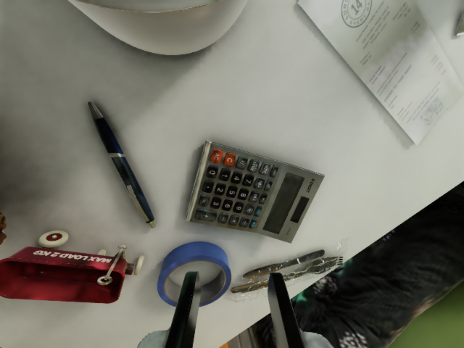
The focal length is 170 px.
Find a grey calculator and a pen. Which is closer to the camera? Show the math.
Grey calculator: at (233, 204), depth ≈ 20.4 cm
Pen: at (106, 130), depth ≈ 15.5 cm
Comparison: 15.5 < 20.4
Closer: pen
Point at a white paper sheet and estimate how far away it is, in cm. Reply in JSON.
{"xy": [402, 54], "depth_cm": 19.2}
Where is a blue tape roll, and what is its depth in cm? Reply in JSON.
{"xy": [212, 289], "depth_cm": 24.8}
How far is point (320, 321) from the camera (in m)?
0.536
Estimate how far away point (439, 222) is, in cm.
53.3
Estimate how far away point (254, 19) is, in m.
0.156
